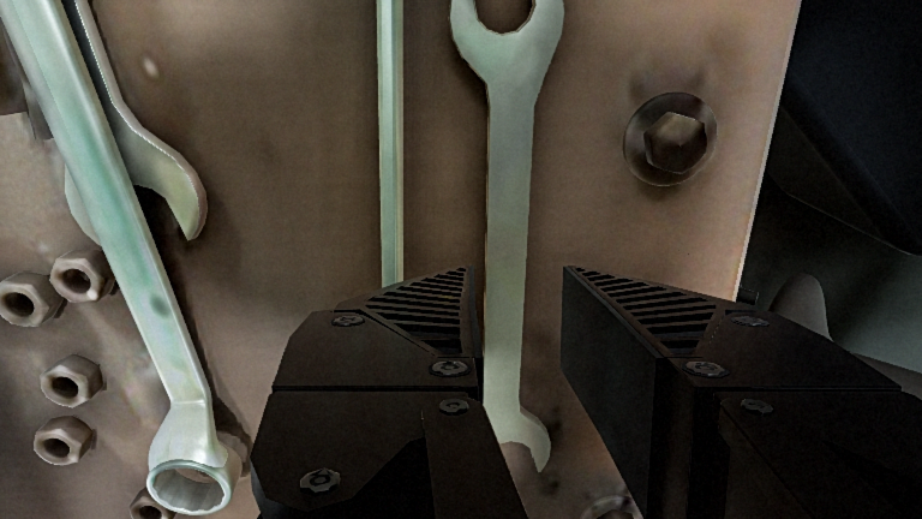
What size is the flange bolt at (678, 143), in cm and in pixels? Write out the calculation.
True span ≈ 1.7 cm
Edges: (643, 134), (707, 151)
Apparent span = sqrt((707 - 643)^2 + (151 - 134)^2) = 66 px
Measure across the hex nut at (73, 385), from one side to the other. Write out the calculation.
True span ≈ 1.5 cm
Edges: (61, 359), (82, 402)
Apparent span = sqrt((82 - 61)^2 + (402 - 359)^2) = 48 px
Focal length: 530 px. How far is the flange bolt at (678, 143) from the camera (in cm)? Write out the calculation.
Distance from the camera = focal length * true span / apparent span = 530 * 1.7 / 66 = 13.7 cm
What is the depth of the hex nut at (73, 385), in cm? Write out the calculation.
Distance from the camera = focal length * true span / apparent span = 530 * 1.5 / 48 = 16.6 cm
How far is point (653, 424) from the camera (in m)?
0.07
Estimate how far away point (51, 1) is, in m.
0.12
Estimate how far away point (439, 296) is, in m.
0.10
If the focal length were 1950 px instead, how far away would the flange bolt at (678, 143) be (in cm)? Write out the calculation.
Distance from the camera = focal length * true span / apparent span = 1950 * 1.7 / 66 = 50.2 cm
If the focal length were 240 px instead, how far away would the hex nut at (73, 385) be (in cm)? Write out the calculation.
Distance from the camera = focal length * true span / apparent span = 240 * 1.5 / 48 = 7.5 cm
